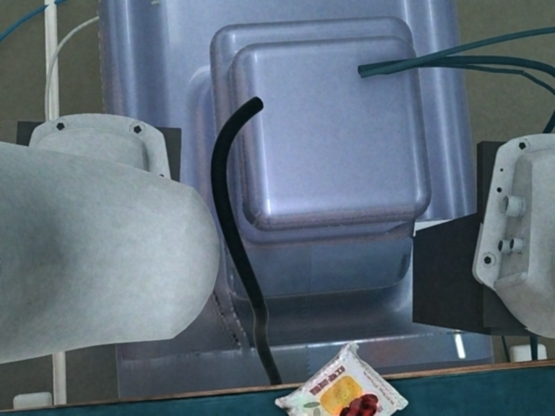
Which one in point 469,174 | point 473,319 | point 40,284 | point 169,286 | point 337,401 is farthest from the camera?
point 469,174

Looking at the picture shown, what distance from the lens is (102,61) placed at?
1.194 metres

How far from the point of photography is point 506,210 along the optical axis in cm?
76.5

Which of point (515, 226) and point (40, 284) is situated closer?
point (40, 284)

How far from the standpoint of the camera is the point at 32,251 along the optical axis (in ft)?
0.988

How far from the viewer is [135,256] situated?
0.393 m

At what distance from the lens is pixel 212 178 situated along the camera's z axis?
2.027 feet

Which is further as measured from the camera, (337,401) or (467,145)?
(467,145)

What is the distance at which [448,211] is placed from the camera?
1.176 meters

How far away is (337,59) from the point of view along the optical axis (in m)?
0.806

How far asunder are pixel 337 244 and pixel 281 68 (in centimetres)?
27.4

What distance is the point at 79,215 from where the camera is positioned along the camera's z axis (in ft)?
1.181

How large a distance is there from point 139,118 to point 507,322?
2.072ft

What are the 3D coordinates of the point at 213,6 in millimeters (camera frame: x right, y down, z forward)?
(-102, -323, 1199)

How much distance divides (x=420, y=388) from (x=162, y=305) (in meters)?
0.470

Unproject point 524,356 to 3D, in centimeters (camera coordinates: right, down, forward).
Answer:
(50.4, 30.3, 152.8)

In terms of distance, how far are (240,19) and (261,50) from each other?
420mm

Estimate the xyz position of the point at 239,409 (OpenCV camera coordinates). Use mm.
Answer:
(-40, 213, 787)

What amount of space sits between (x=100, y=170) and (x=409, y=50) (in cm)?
50.2

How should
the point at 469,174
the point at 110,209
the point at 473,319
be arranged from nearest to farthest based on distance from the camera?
the point at 110,209
the point at 473,319
the point at 469,174

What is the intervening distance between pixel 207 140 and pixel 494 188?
495mm

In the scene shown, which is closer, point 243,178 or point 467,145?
point 243,178

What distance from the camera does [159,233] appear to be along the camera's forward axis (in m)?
0.407
